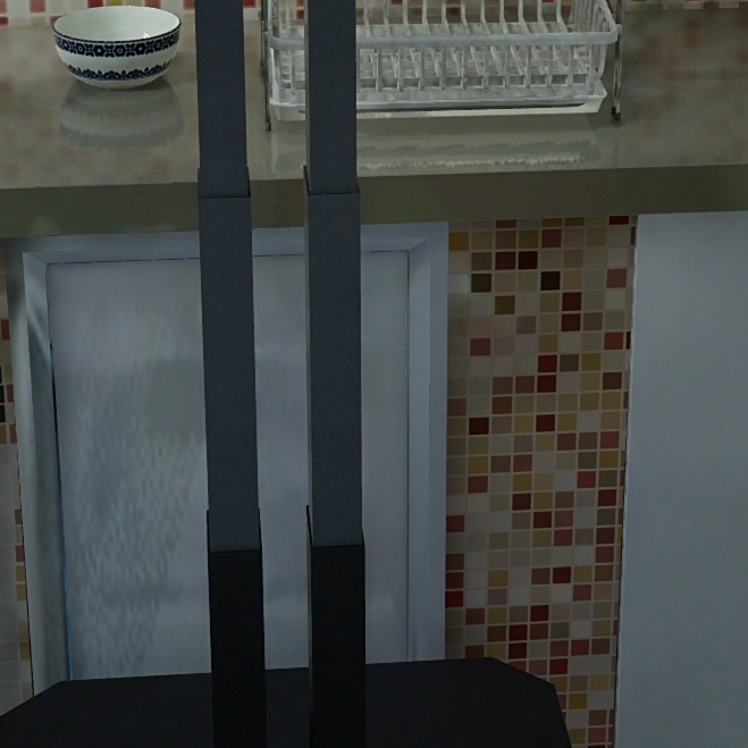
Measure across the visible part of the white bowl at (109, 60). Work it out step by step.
True size ≈ 14.5 cm
Edge pixels: (55, 47), (177, 47)
Size in the image = 177 - 55 = 122 px
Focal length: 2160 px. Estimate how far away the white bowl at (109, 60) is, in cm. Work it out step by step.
Distance from the camera = focal length · true size / size in the image = 2160 · 14.5 / 122 = 256.7 cm
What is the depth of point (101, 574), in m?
2.474
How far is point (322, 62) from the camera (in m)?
1.822
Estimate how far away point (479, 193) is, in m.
2.333
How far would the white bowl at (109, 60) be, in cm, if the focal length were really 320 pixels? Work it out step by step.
Distance from the camera = focal length · true size / size in the image = 320 · 14.5 / 122 = 38.0 cm
